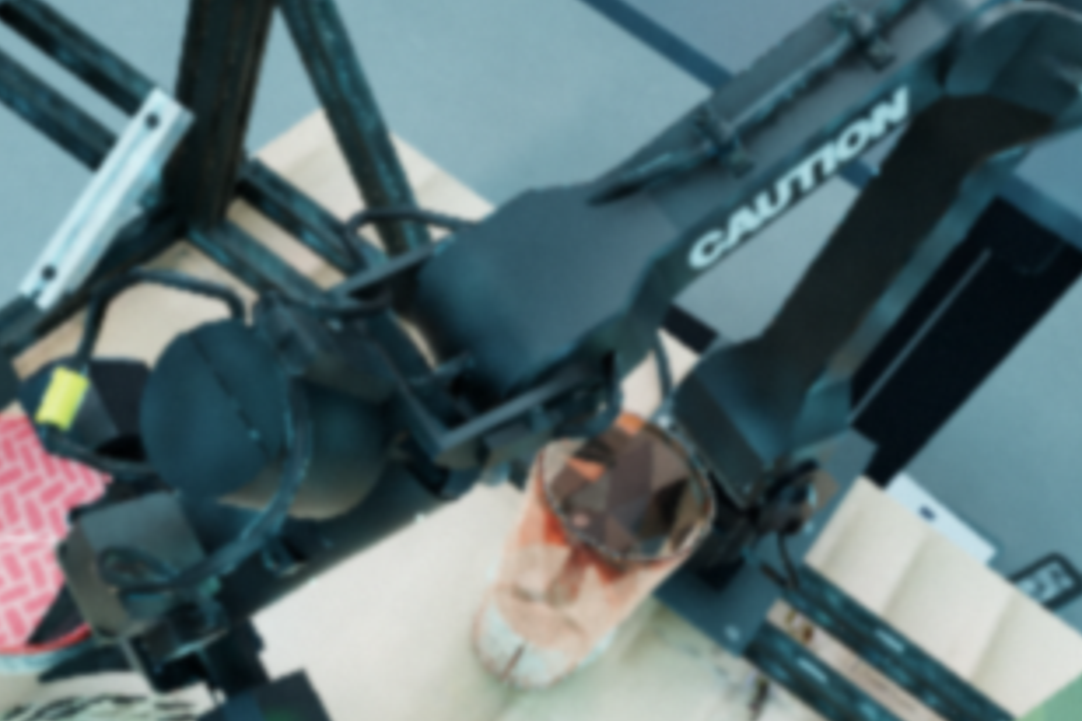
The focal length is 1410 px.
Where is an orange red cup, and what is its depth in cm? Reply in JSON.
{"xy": [611, 498], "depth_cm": 73.1}
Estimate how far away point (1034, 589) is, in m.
2.013
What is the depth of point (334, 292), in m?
0.487
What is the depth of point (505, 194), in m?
2.174
